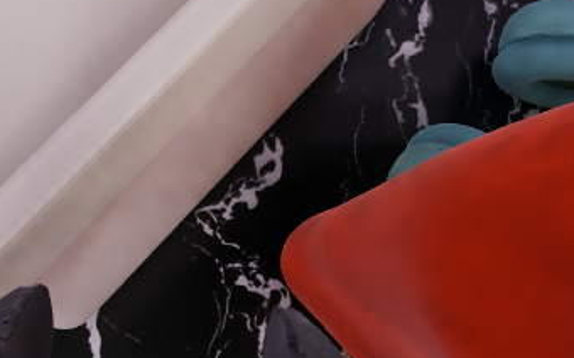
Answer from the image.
How far is pixel 525,281 from where the picture was taken?
a) 141 mm b) 204 mm
Answer: b
farther from camera: pixel 392,218 than pixel 63,71?
a) No b) Yes
Answer: b
Distance of pixel 188,353 from the lens?
a) 463 mm b) 256 mm c) 837 mm
Answer: a
how far away is pixel 485,76 from the camera in this shot
a) 1055 mm b) 4404 mm c) 517 mm d) 2156 mm
Answer: c
